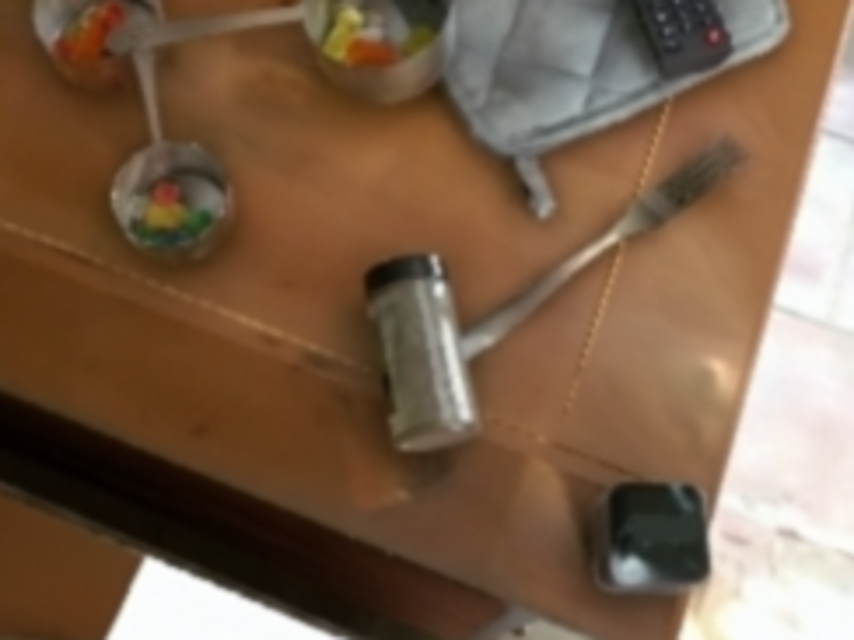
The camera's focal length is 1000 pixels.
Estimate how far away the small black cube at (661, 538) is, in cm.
43.9
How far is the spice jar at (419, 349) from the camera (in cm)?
49.4
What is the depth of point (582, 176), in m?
0.558
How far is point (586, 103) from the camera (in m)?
0.565
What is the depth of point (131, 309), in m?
0.536
